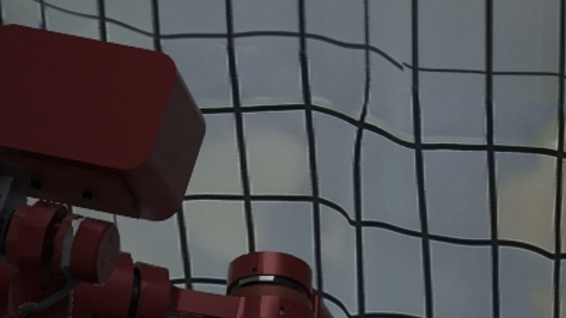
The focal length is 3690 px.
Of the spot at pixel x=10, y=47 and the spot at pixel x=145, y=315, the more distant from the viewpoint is the spot at pixel x=145, y=315.
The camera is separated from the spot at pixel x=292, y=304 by 2.42 m.
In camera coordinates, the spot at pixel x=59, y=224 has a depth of 1.93 m.
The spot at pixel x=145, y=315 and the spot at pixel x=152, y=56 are 0.50 m apart.
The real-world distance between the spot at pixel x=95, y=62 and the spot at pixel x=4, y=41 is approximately 0.05 m.
